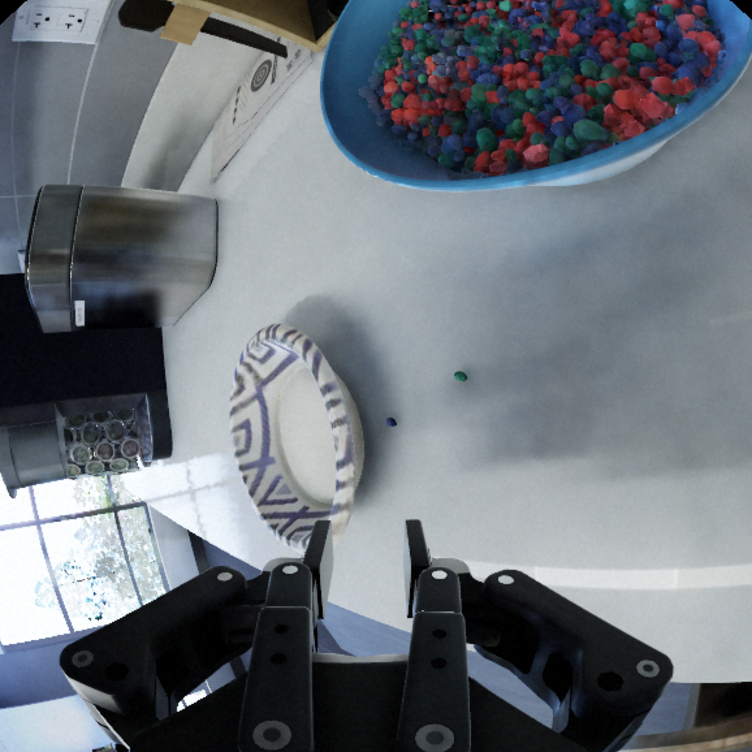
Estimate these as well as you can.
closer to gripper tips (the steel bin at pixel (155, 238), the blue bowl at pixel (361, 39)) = blue bowl
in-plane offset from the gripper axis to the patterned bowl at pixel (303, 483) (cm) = left: 5 / down: 2
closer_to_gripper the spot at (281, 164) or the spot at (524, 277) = spot at (524, 277)
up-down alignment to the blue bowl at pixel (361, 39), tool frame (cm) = up: 24
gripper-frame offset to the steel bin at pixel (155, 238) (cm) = left: 23 / up: 20 / forward: 20
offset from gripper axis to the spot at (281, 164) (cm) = left: 8 / up: 24
